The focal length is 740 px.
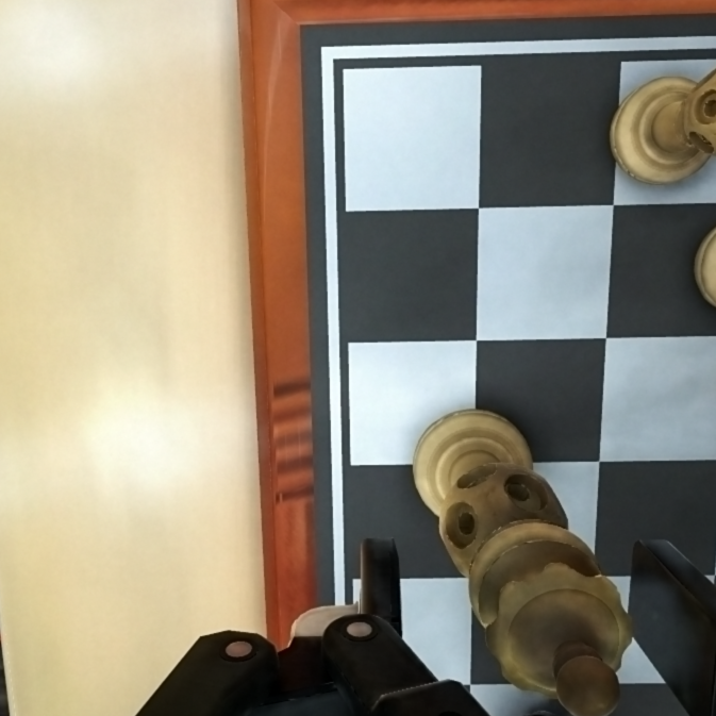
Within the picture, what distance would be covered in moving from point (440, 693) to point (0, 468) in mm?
214

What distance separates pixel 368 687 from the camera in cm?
9.9

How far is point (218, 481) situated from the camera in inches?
10.12

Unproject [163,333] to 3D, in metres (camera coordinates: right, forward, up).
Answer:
(-0.066, 0.248, 0.008)

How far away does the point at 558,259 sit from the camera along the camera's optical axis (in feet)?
0.738

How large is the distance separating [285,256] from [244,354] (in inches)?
1.63

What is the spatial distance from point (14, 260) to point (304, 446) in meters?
0.115

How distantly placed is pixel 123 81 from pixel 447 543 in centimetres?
17.2

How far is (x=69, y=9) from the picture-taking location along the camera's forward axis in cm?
23.2

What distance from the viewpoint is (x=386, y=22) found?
21.4 centimetres

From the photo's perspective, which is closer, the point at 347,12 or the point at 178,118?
the point at 347,12

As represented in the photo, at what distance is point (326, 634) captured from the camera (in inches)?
4.44

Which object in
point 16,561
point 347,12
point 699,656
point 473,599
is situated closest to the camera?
point 699,656

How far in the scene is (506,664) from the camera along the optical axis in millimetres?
132

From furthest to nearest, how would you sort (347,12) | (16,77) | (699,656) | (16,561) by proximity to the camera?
(16,561), (16,77), (347,12), (699,656)

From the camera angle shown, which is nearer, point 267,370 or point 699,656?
point 699,656

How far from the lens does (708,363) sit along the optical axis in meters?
0.230

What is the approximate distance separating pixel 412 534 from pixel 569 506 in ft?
0.168

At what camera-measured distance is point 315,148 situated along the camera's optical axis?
21.9 cm

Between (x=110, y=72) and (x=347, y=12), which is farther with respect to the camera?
(x=110, y=72)

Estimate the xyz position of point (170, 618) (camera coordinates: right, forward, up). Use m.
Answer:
(-0.069, 0.266, -0.096)

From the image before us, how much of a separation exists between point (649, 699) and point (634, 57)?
0.673ft

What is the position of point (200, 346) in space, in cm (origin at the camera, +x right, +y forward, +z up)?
(-5.3, 24.9, 0.4)
